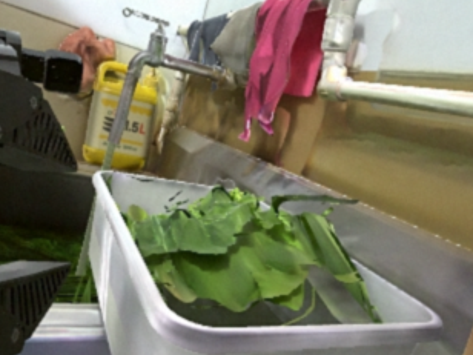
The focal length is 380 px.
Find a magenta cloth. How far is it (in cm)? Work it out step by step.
Location: (284, 40)
Endpoints: (251, 56), (319, 66)
Apparent size = √((319 - 251)² + (66 - 56)²) = 69 px
True size ≈ 9.1 cm
Depth = focal length · true size / apparent size = 380 · 9.1 / 69 = 50.1 cm
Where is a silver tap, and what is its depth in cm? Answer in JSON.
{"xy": [200, 69], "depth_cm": 62.3}
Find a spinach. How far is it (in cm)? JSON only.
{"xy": [238, 235], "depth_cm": 30.7}
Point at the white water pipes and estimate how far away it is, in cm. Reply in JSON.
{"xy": [443, 102], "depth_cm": 31.3}
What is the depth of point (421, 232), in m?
0.338
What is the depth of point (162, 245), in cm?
27.7
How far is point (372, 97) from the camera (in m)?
0.381
